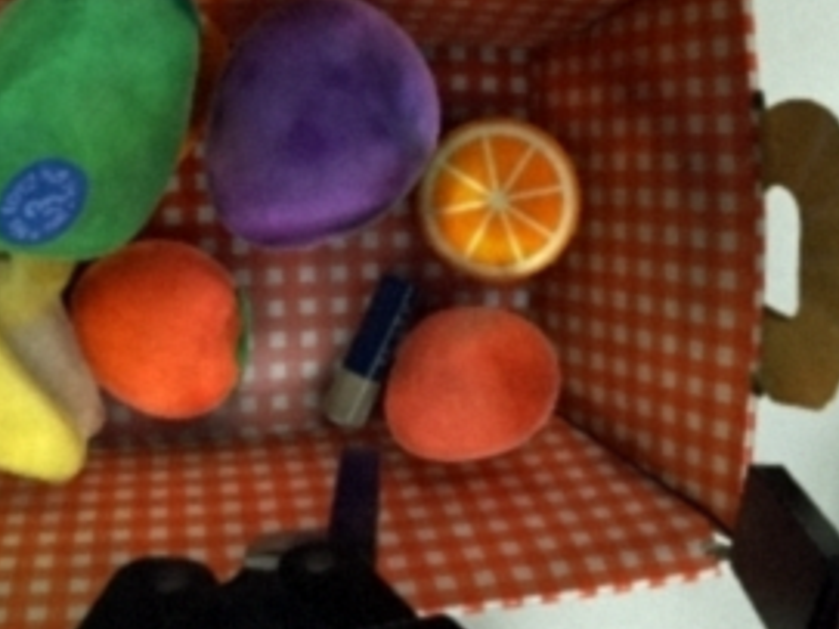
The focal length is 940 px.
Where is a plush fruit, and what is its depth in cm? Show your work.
Location: (453, 395)
Edge pixels: (387, 384), (560, 384)
Size in pixels = 560 - 387 = 173 px
Physical size: about 4.9 cm
Depth = focal length * physical size / size in pixels = 940 * 4.9 / 173 = 26.6 cm
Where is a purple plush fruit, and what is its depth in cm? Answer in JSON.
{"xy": [292, 109], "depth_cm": 21.8}
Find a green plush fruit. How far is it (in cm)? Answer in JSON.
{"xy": [103, 4], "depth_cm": 16.4}
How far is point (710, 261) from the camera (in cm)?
24.2
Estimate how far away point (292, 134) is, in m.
0.220
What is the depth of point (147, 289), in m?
0.240
